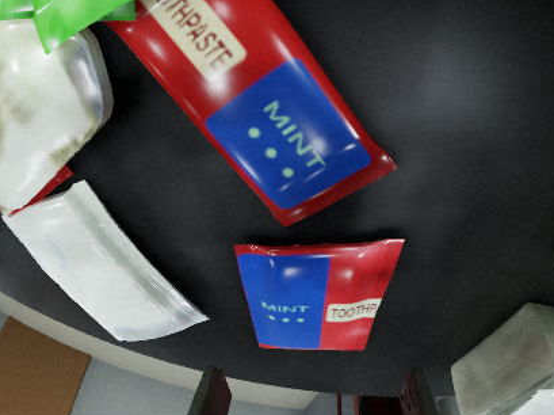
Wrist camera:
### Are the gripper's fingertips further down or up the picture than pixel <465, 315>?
Down

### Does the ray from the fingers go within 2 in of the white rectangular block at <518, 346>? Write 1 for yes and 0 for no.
0

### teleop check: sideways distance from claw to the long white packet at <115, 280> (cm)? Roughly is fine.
10 cm left

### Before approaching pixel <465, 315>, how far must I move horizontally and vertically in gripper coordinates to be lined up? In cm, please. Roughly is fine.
9 cm right, then 2 cm down

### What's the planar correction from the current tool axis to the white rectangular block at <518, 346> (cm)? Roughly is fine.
12 cm right, then 3 cm down

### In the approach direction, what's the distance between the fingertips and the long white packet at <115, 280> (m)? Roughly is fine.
0.03 m

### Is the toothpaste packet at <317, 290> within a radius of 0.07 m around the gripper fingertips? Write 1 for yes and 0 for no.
1

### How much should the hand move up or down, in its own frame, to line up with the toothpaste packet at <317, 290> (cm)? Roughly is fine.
2 cm up

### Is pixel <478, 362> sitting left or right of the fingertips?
Right

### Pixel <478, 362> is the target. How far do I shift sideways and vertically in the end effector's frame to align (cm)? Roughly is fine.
11 cm right, then 6 cm down

